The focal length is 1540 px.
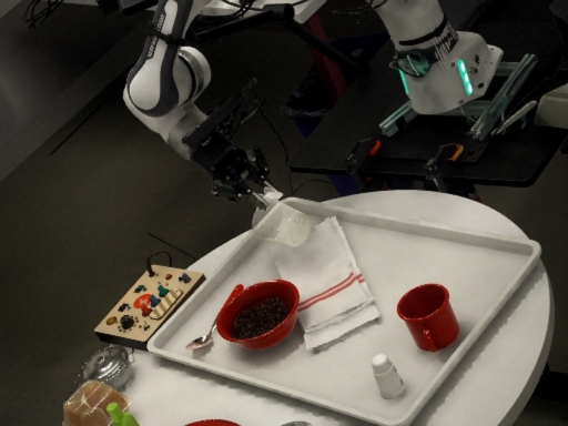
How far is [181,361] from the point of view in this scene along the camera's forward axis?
2.811m

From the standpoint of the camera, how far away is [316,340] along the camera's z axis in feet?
8.941

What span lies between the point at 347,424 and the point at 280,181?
2149 millimetres

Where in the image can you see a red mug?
[424, 323]

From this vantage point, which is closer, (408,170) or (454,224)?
(454,224)

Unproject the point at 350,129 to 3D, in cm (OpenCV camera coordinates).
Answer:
(13.9, -17.7, 324.4)

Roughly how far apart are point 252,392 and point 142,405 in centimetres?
22.7

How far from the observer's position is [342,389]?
2605 millimetres

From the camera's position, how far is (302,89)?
4239 millimetres

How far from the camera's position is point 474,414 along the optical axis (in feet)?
8.001

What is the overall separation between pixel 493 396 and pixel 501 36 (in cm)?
106.6

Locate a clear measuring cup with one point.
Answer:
(288, 226)

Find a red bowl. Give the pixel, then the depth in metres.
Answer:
(277, 293), 2.837 metres

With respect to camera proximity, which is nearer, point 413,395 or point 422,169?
point 413,395

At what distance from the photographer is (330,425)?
100.62 inches

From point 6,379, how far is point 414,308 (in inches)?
81.73

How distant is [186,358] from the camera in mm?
2807

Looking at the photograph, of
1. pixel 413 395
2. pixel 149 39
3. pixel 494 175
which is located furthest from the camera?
pixel 494 175

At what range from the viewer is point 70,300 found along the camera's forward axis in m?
4.595

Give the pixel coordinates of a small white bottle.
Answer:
(394, 384)

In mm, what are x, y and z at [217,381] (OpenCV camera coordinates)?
(-119, 303, 2770)
